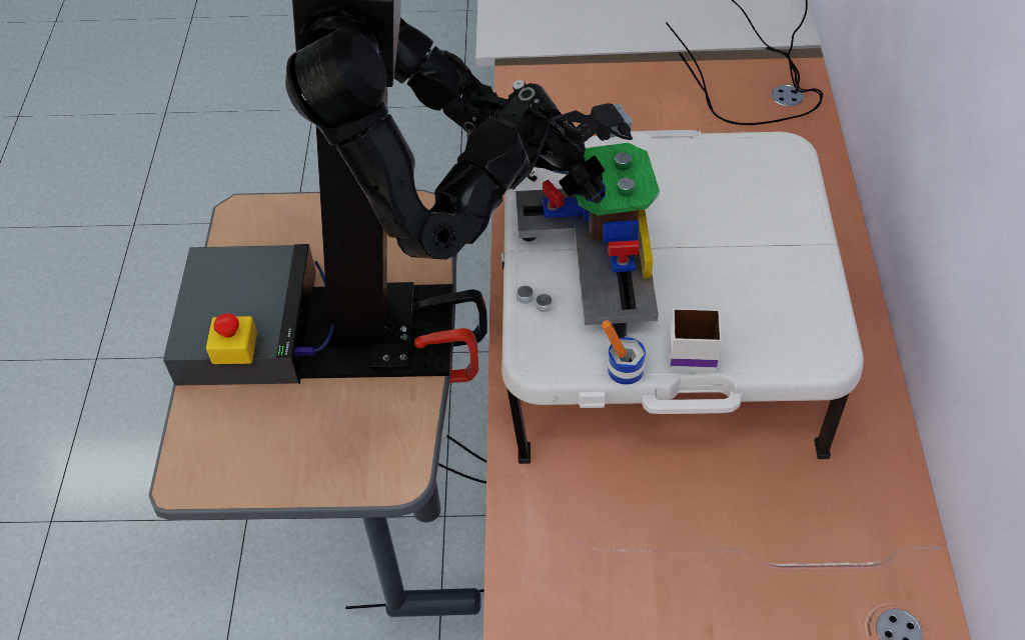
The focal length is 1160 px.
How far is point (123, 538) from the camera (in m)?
2.605
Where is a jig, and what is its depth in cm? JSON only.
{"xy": [625, 285], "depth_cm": 171.4}
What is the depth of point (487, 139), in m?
1.456
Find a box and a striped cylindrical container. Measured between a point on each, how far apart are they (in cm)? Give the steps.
Box: pixel (687, 333), depth ~ 168.5 cm
Striped cylindrical container: pixel (626, 375), depth ~ 164.3 cm
Difference across the image ~ 11.0 cm
Depth difference = 168.5 - 164.3 = 4.2 cm
Distance = sqrt(difference across the image**2 + depth difference**2) = sqrt(11.0**2 + 4.2**2) = 11.8 cm
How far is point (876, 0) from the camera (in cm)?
204.5
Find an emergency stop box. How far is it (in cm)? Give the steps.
Pixel: (230, 339)
Edges: (208, 336), (255, 343)
Size in pixels = sqrt((255 - 208)**2 + (343 - 336)**2) = 48 px
Real size ~ 7.3 cm
Distance = focal length * real size / size in pixels = 1160 * 7.3 / 48 = 176.4 cm
